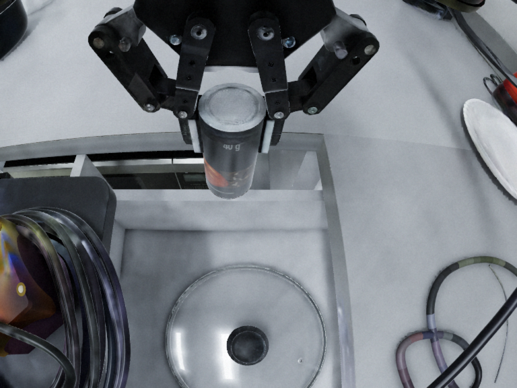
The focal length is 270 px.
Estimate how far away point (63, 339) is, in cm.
14.9
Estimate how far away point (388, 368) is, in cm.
19.3
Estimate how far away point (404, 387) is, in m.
0.179
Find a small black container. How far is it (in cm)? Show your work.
Pixel: (233, 166)
Edge pixels: (203, 162), (257, 156)
Span in pixels = sqrt((257 - 203)^2 + (162 - 156)^2) = 54 px
Physical span: about 3.8 cm
Depth = focal length * physical span / span in pixels = 270 * 3.8 / 54 = 19.0 cm
